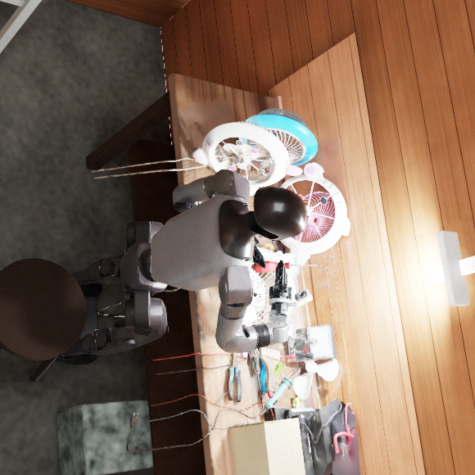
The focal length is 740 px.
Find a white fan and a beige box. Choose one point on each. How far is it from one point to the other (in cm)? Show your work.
White fan: pixel (220, 160), depth ≈ 238.3 cm
Beige box: pixel (277, 465), depth ≈ 203.9 cm
Offset across the image ≈ 90.4 cm
Depth offset = 238.3 - 203.9 = 34.4 cm
Straight-line distance = sqrt(offset across the image^2 + depth offset^2) = sqrt(90.4^2 + 34.4^2) = 96.7 cm
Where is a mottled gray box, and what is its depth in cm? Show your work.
Pixel: (96, 432)
Edge pixels: (59, 442), (150, 435)
Size in the image = sqrt((150 - 59)^2 + (442 - 435)^2) = 91 px
Physical size ≈ 30.8 cm
Depth = focal length * physical size / size in the image = 740 * 30.8 / 91 = 250.5 cm
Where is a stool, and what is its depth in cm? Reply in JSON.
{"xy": [48, 309], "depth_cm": 218.5}
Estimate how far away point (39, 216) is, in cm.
270.6
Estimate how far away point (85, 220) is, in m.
2.821
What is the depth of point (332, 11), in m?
2.440
